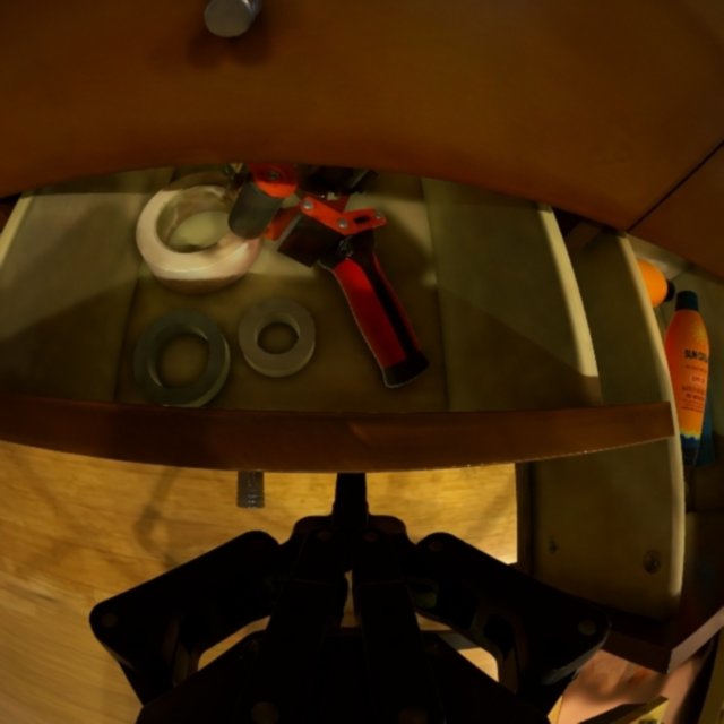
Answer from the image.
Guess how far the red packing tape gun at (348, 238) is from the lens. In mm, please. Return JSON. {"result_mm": 248}
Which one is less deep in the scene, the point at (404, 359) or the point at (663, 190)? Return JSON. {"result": "point at (663, 190)"}
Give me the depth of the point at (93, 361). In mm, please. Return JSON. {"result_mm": 209}
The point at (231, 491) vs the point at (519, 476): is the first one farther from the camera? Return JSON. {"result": true}
